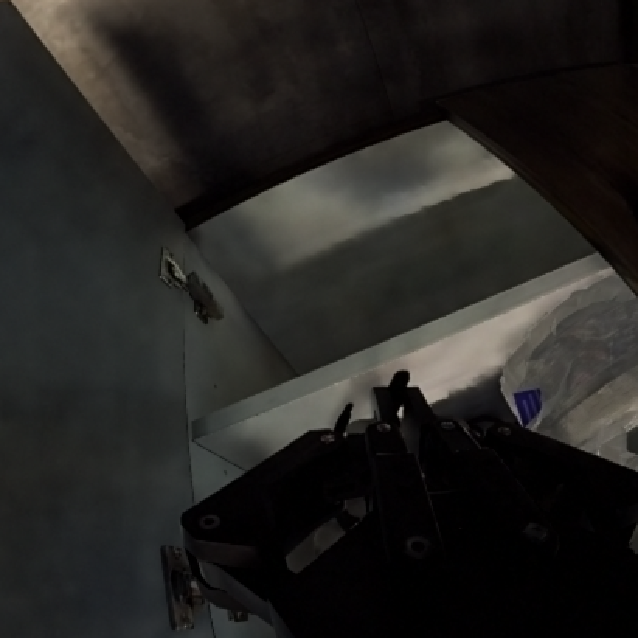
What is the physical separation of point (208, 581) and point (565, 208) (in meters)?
0.36

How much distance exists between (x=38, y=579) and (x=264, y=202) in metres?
0.46

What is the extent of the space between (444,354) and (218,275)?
14.55 inches

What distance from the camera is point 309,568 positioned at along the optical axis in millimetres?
68

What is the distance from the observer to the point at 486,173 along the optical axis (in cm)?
52.7

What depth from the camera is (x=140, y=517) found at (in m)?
0.20

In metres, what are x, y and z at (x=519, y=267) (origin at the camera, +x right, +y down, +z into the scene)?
(0.390, -0.108, 0.701)

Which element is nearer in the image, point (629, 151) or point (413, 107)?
point (629, 151)

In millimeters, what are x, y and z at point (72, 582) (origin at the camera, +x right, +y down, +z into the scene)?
(-118, 121, 130)

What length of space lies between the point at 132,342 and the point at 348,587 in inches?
10.61

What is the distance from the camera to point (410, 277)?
0.66 m

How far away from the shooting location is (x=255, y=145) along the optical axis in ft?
1.80

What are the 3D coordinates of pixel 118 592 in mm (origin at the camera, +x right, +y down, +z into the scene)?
(-107, 140, 152)

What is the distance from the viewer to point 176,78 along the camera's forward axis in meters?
0.44

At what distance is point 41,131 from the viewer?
249 mm

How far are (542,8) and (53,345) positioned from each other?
771mm

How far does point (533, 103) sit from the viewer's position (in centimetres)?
39.0

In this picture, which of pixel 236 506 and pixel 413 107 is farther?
pixel 413 107

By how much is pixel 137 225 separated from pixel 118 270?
0.09 metres

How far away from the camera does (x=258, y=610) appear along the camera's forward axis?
67 mm

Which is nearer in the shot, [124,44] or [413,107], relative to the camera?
[124,44]

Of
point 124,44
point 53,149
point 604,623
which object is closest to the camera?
point 604,623

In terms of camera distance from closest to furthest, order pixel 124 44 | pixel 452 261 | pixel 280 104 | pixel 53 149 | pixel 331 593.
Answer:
pixel 331 593 < pixel 53 149 < pixel 124 44 < pixel 280 104 < pixel 452 261
